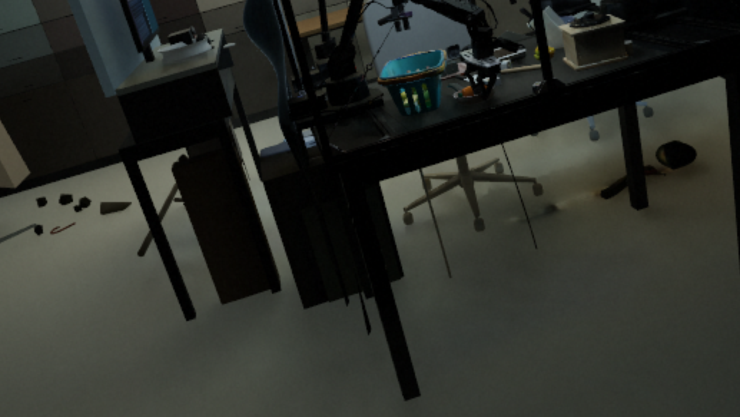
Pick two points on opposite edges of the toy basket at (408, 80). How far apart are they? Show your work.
Real span ≈ 17.4 cm
Edge pixels: (377, 83), (440, 83)
Span in the image = 440 − 377 = 63 px
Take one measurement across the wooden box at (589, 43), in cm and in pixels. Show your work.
Real span ≈ 18.3 cm
Edge pixels: (563, 49), (624, 36)
Span in the image = √((624 − 563)² + (49 − 36)²) = 62 px
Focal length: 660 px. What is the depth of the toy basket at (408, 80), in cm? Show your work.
Depth = focal length × real span / span in the image = 660 × 17.4 / 63 = 182.3 cm
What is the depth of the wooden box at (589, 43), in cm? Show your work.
Depth = focal length × real span / span in the image = 660 × 18.3 / 62 = 194.8 cm
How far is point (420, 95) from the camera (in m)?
1.845
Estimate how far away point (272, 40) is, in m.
2.085
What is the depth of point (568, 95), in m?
1.720
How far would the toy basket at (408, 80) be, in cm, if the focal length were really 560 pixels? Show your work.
Depth = focal length × real span / span in the image = 560 × 17.4 / 63 = 154.7 cm
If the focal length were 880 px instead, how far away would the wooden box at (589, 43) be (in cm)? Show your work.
Depth = focal length × real span / span in the image = 880 × 18.3 / 62 = 259.7 cm
